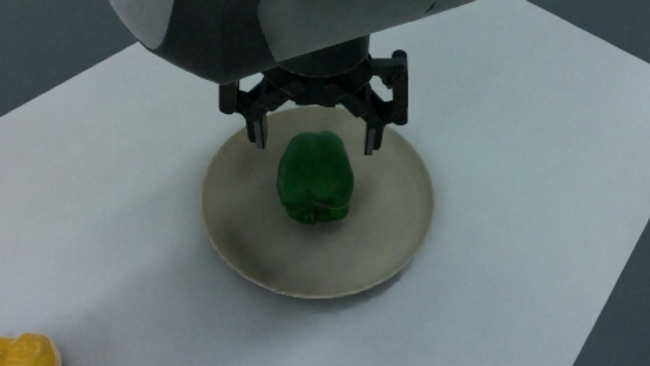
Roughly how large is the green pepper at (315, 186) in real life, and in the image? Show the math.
Real span: about 9.0 cm
Opposite edges: (315, 132), (315, 223)
Span in the image = 223 - 132 = 91 px
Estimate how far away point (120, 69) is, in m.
0.63
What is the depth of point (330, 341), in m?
0.47
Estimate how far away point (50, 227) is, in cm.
49.9
